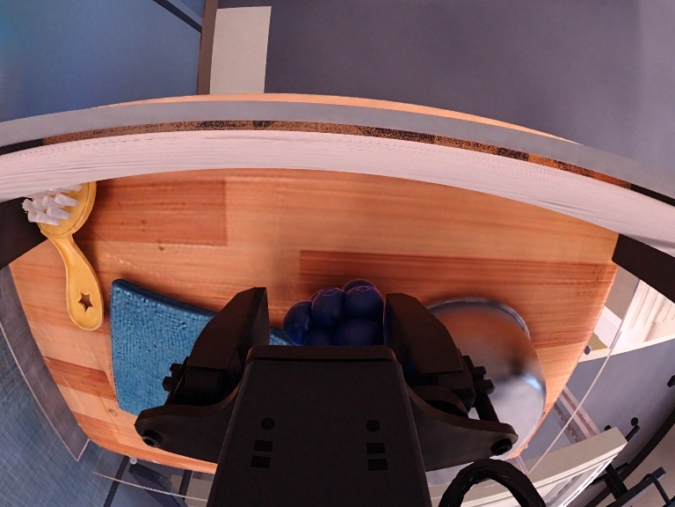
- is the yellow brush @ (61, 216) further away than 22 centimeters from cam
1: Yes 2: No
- 2
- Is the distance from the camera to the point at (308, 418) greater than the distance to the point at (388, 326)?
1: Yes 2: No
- 2
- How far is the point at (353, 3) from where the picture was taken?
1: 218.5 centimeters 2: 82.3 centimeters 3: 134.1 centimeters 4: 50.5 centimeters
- 4
